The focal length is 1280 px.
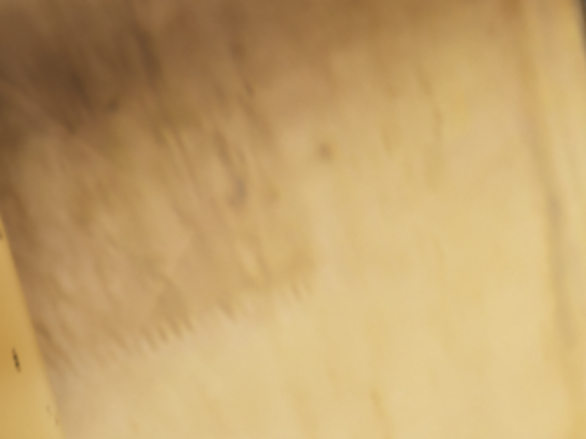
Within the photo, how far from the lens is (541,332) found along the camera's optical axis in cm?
31.5

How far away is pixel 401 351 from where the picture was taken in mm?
309

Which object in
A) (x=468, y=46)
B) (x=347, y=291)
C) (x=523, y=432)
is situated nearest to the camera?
(x=468, y=46)

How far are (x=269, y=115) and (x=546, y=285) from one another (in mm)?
82

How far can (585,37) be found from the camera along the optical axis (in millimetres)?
282

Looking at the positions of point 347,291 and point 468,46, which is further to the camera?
point 347,291

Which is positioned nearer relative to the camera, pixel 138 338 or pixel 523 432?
pixel 138 338

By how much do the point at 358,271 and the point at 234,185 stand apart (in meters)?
0.037

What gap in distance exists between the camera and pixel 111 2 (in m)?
0.256

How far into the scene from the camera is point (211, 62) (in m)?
0.267

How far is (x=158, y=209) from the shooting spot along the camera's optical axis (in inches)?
10.99

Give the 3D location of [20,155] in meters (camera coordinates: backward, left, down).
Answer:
(-0.267, 0.057, -0.014)

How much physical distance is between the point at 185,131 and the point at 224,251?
0.101 ft

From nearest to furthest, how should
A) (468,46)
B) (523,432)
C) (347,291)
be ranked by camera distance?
(468,46)
(347,291)
(523,432)

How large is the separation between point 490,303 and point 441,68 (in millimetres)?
62

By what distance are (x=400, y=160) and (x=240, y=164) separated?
3.6 centimetres

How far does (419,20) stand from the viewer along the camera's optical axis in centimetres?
27.2

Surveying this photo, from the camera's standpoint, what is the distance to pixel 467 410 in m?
0.321

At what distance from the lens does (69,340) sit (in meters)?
0.289

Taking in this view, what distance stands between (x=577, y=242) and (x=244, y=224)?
0.259 ft

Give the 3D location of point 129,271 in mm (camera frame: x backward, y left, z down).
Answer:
(-284, 36, 11)

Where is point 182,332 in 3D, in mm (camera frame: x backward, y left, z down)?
(-295, 25, 26)
